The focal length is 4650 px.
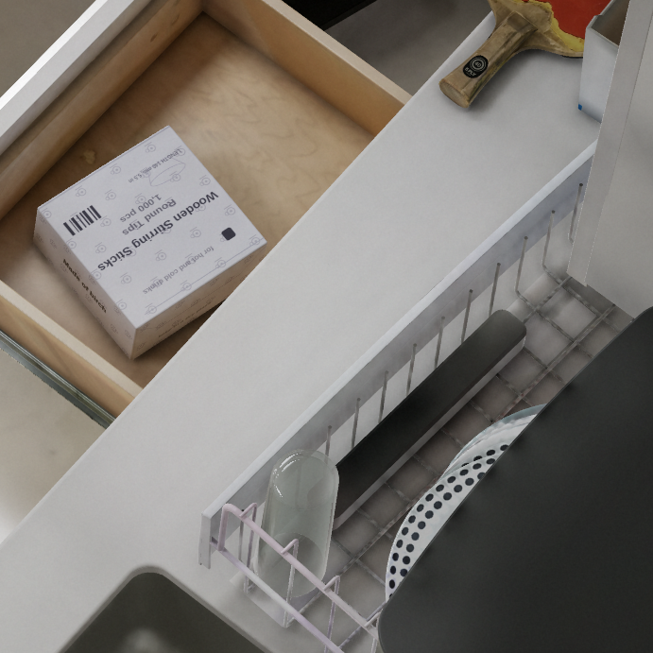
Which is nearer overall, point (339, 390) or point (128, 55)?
point (339, 390)

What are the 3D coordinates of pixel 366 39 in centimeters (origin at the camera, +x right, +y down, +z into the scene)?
(4.3, -31.4, 508.6)

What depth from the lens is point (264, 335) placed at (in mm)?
3954

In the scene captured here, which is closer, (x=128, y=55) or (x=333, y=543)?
(x=333, y=543)

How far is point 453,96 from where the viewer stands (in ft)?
13.321

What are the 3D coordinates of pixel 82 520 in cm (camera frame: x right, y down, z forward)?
(-20.3, 16.1, 386.6)

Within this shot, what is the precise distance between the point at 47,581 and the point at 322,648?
23.4 cm

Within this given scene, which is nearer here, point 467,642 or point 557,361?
point 467,642

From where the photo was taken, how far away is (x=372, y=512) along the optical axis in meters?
3.886

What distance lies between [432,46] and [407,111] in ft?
3.392

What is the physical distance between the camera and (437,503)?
379.5 cm

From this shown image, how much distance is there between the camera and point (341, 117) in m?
4.240

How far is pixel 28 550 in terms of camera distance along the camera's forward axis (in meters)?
3.850

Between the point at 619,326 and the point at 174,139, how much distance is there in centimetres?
45.1

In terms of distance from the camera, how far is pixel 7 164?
4091mm

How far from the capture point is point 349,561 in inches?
152.16

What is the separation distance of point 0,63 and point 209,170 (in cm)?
88.4
